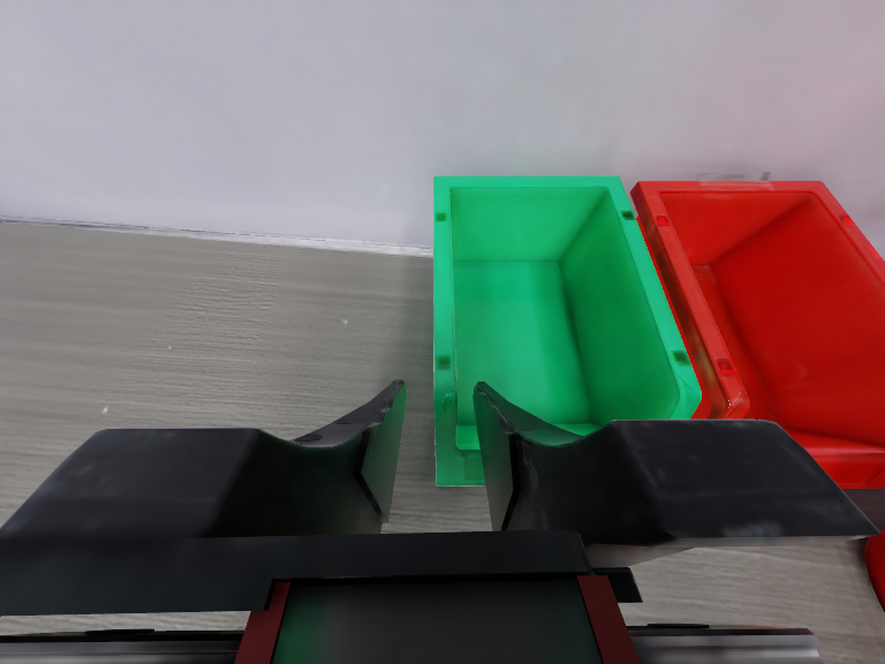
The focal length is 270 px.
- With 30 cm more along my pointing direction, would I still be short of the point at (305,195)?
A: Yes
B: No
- B
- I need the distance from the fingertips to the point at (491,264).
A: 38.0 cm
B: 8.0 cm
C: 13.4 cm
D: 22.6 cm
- C
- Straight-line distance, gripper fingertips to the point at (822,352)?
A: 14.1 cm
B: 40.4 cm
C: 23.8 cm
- C
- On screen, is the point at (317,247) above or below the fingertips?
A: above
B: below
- A
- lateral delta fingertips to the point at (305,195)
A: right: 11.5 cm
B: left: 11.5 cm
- B
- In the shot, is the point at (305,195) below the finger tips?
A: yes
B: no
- B
